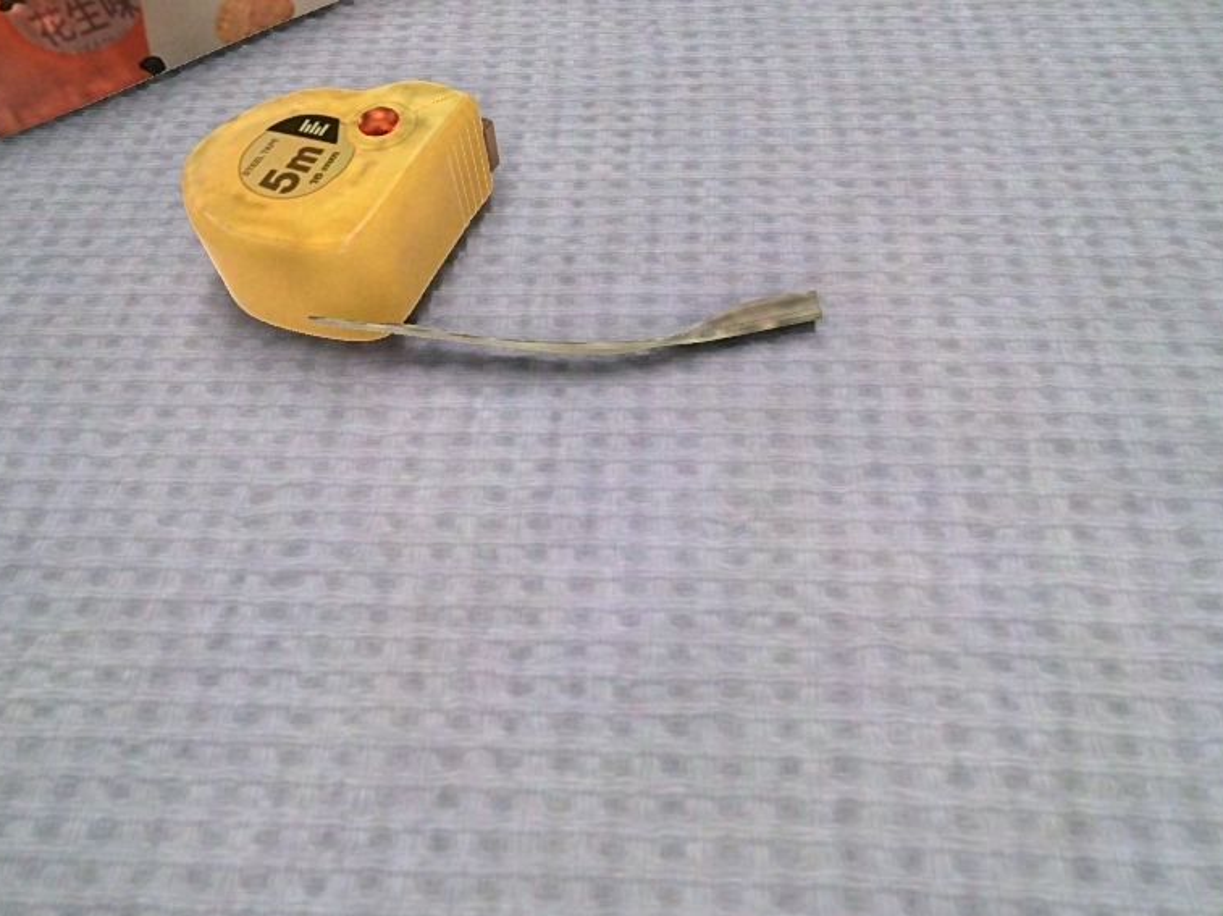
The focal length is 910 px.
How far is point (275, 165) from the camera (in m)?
0.233
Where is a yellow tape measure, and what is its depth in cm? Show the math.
Location: (325, 176)
Opposite edges: (192, 225), (482, 203)
Span in the image = sqrt((482 - 192)**2 + (225 - 203)**2) = 291 px
Physical span ~ 7.9 cm
Depth = focal length * physical span / span in the image = 910 * 7.9 / 291 = 24.7 cm
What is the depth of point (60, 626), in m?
0.207
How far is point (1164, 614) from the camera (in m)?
0.194
